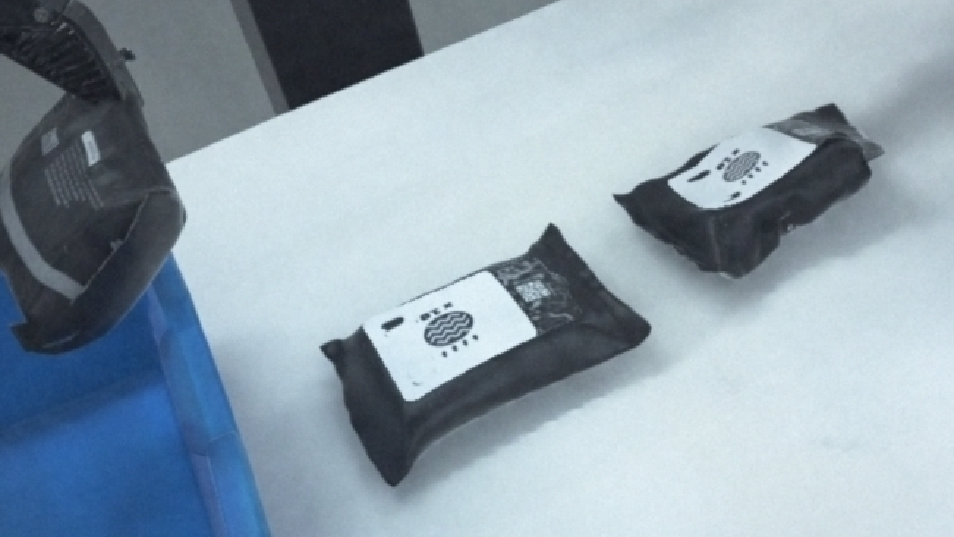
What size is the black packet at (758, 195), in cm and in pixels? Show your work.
Physical size: about 12.0 cm
Opposite edges: (663, 242), (874, 140)
Size in the image = sqrt((874 - 663)^2 + (242 - 140)^2) = 234 px
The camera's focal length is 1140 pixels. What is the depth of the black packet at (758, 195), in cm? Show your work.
Depth = focal length * physical size / size in the image = 1140 * 12.0 / 234 = 58.5 cm
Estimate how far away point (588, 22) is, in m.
0.752
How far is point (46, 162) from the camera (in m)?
0.414
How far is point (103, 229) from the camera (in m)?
0.382
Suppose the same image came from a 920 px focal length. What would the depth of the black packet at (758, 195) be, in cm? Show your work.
Depth = focal length * physical size / size in the image = 920 * 12.0 / 234 = 47.2 cm
